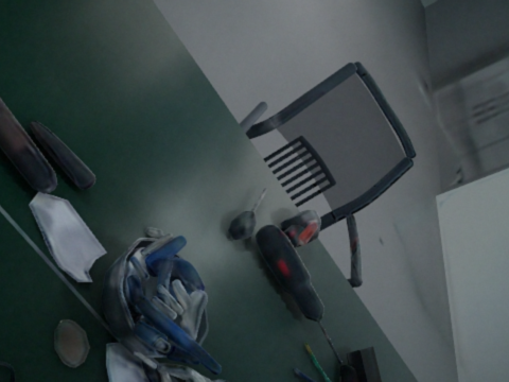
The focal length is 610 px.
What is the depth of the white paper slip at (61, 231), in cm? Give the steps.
Actual size ≈ 10.3 cm
Endpoints: (34, 196), (90, 269)
Apparent size = √((90 − 34)² + (269 − 196)²) = 92 px
Depth = focal length × actual size / apparent size = 610 × 10.3 / 92 = 68.3 cm
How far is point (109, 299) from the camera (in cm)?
67.4
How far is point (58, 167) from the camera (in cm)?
72.8
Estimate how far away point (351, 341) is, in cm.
120.5
